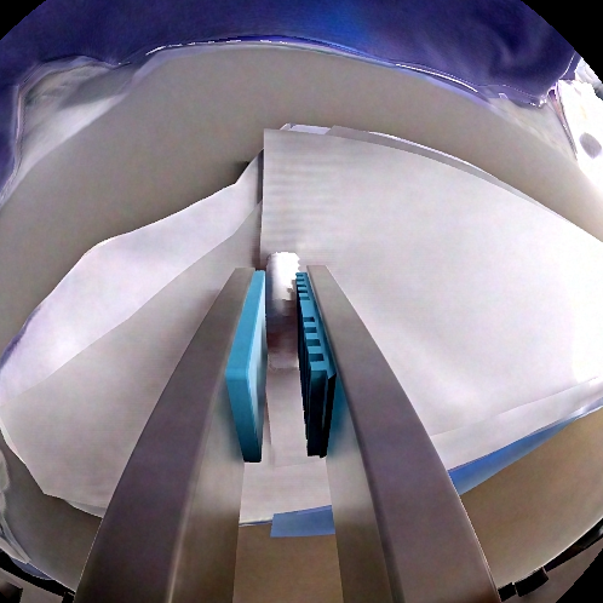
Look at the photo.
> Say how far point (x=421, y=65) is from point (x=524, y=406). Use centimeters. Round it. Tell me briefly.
Going straight from point (x=421, y=65) to point (x=524, y=406) covers 19 cm.
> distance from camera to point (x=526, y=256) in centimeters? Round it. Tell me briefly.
The distance from the camera to point (x=526, y=256) is 9 cm.
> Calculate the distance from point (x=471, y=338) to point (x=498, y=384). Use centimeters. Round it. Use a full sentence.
A string stretched from point (x=471, y=338) to point (x=498, y=384) would measure 3 cm.
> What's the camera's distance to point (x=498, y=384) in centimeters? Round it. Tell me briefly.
The z-distance from the camera to point (x=498, y=384) is 9 cm.
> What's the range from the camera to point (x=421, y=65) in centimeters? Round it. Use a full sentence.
The distance between the camera and point (x=421, y=65) comes out to 10 cm.
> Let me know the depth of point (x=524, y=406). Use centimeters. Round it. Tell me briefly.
Point (x=524, y=406) has a depth from the camera of 10 cm.
